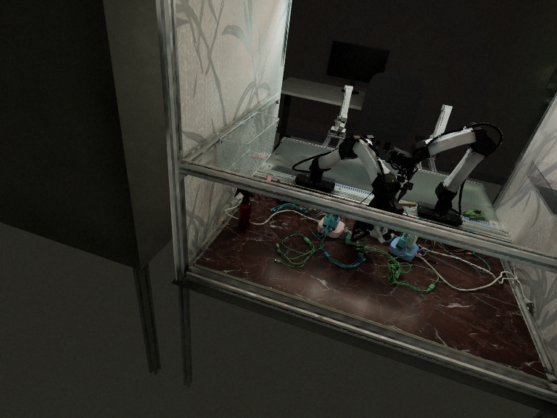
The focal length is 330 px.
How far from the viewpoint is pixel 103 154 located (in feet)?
3.087

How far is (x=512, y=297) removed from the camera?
1187mm

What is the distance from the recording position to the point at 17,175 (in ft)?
3.618

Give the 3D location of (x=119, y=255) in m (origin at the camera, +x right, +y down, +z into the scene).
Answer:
(-0.558, 0.164, 1.156)

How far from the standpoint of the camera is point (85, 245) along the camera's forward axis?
118.5 centimetres

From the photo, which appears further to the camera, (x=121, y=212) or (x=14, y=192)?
(x=14, y=192)

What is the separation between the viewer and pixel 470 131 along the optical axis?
1322 millimetres

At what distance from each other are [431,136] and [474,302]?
1.294 metres

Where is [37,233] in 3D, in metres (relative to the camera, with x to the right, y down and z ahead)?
(-0.905, 0.091, 1.238)

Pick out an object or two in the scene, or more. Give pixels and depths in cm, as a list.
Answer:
- green charging cable [306, 239]: 129.5 cm
- teal charging cable [361, 255]: 126.2 cm
- red spray bottle [243, 219]: 128.4 cm
- white power strip cord [527, 302]: 119.0 cm

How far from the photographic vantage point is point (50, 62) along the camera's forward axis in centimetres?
83.8

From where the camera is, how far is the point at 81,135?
3.050ft

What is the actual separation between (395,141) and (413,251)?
1.895 metres

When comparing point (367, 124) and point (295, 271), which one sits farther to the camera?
point (367, 124)

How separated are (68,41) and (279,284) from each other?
882mm

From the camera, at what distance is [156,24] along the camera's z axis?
0.900 m

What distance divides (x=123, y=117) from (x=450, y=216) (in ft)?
4.677
